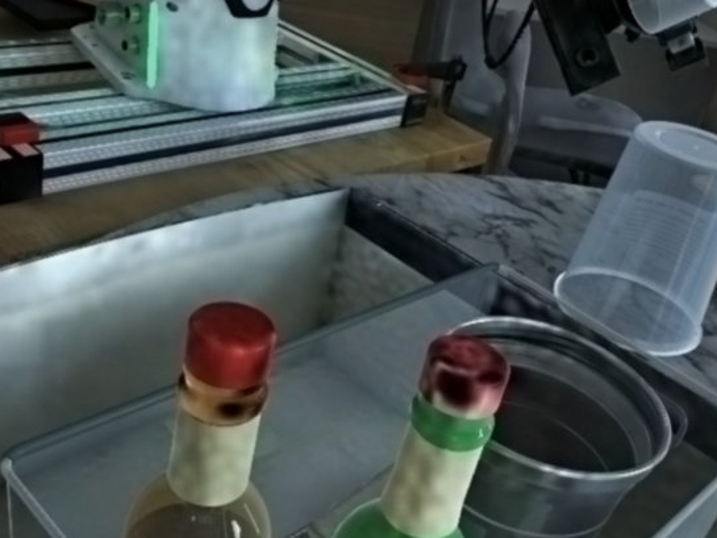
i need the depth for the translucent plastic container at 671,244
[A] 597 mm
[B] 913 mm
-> A
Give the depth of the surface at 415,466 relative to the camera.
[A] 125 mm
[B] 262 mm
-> B
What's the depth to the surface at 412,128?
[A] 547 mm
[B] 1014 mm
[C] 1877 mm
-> B
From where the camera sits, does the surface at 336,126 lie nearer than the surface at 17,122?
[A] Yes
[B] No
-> B
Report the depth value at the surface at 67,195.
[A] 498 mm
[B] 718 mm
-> B
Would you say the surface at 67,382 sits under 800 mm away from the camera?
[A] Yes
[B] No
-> A
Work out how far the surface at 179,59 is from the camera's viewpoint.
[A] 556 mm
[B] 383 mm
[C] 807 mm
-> C
